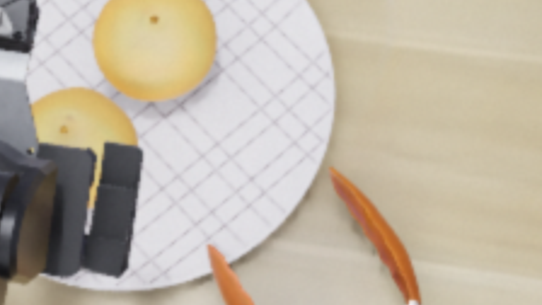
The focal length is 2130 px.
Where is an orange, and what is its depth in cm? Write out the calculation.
Pixel: (160, 56)
Endpoints: (91, 41), (217, 41)
Apparent size = 217 - 91 = 126 px
Physical size: about 7.6 cm
Distance from the camera = focal length * physical size / apparent size = 2130 * 7.6 / 126 = 128.5 cm
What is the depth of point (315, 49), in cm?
131.4
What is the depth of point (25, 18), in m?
1.03
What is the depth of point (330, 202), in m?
1.29
